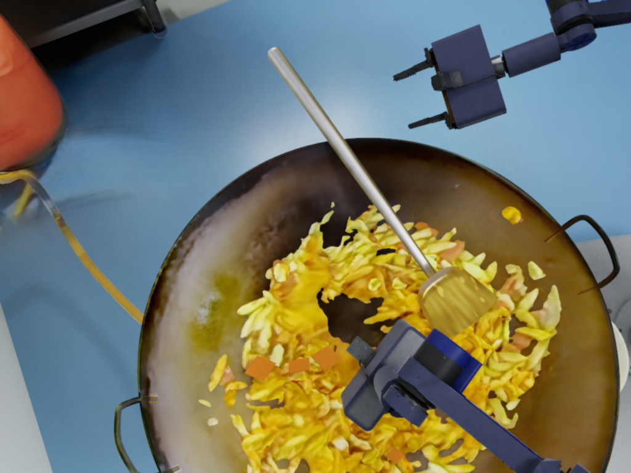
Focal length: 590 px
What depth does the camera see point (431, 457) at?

It's about 88.2 centimeters away.

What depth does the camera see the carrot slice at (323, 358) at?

It's about 94.6 centimeters away.

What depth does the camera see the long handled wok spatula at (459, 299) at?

It's about 92.2 centimeters away.

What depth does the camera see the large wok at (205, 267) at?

It's about 90.0 centimeters away.

